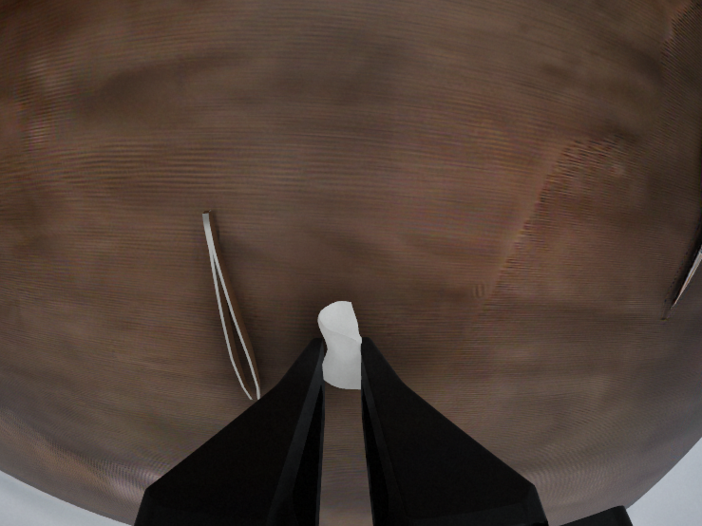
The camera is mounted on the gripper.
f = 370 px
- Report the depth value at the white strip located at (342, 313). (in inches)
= 4.0
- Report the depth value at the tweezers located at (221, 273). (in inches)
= 4.4
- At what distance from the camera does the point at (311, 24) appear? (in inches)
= 3.3
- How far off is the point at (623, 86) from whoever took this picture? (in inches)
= 3.5
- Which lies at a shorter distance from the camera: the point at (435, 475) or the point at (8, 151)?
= point at (435, 475)
